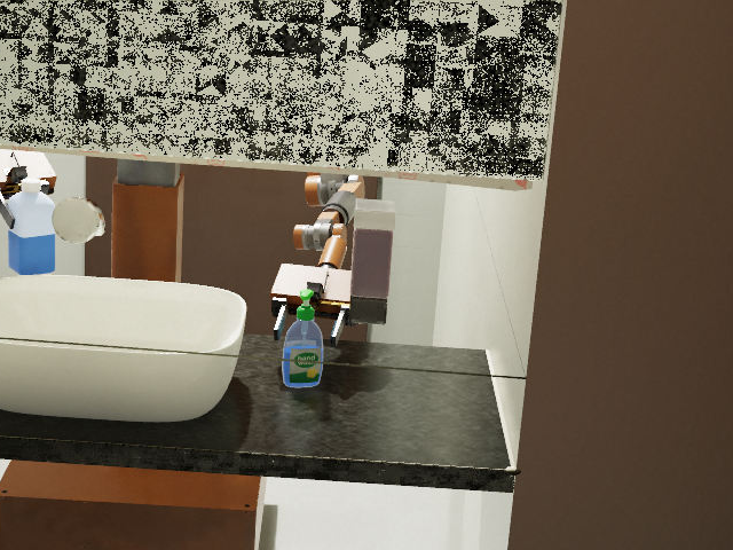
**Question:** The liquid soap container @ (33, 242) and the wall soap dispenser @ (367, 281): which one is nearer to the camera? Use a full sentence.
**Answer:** Comparing how far the liquid soap container @ (33, 242) and the wall soap dispenser @ (367, 281) are from the camera, the nearer is the wall soap dispenser.

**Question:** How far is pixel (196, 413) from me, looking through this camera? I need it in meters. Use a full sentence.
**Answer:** The z-distance from the camera to pixel (196, 413) is 2.24 m.

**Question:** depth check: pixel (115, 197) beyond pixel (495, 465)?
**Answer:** Yes

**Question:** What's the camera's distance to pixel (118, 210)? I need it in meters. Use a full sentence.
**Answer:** The estimated depth of pixel (118, 210) from the camera is 3.07 m.

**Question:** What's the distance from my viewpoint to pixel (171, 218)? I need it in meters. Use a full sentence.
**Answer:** The estimated depth of pixel (171, 218) from the camera is 3.08 m.

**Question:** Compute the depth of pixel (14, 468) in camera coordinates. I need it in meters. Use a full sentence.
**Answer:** The picture puts pixel (14, 468) at a depth of 3.17 m.

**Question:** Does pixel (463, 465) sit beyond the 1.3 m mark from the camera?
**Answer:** Yes

